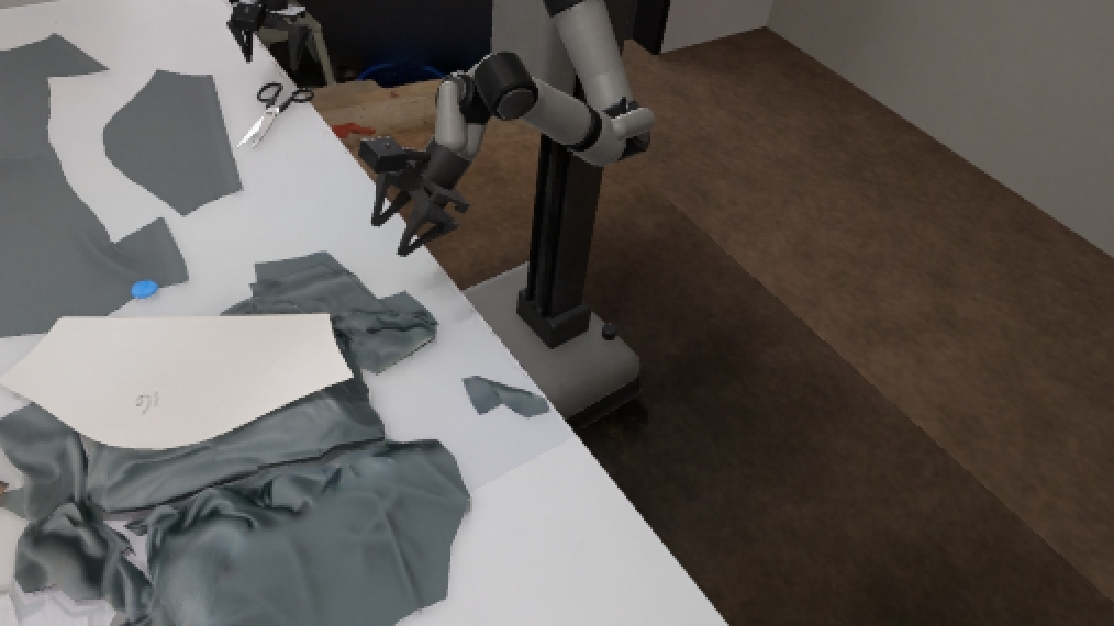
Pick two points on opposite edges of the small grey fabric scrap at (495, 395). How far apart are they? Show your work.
True size ≈ 10.2 cm
Opposite edges: (468, 394), (544, 398)
Size in pixels = sqrt((544 - 468)^2 + (398 - 394)^2) = 76 px
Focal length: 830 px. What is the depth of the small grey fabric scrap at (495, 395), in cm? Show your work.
Depth = focal length * true size / size in pixels = 830 * 10.2 / 76 = 111.4 cm
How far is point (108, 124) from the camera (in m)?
1.41
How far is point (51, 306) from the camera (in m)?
1.12
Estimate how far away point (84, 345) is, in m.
1.04
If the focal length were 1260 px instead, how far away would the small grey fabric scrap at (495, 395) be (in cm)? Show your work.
Depth = focal length * true size / size in pixels = 1260 * 10.2 / 76 = 169.1 cm
